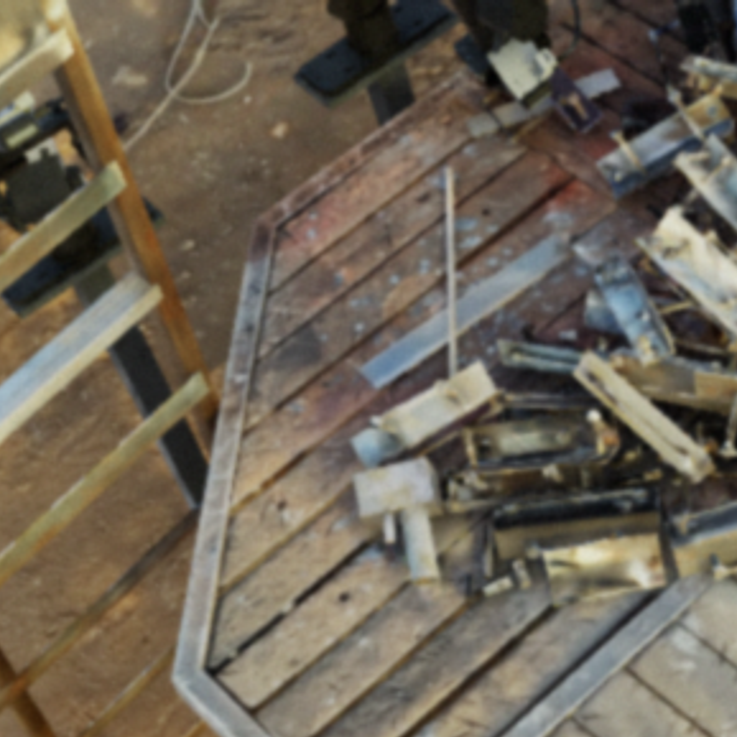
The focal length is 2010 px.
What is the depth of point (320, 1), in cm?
372.2
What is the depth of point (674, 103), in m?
2.26
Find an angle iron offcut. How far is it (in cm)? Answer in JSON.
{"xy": [646, 567], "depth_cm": 200.8}
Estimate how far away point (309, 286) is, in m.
2.32
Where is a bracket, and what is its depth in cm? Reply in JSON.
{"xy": [631, 174], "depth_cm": 232.9}
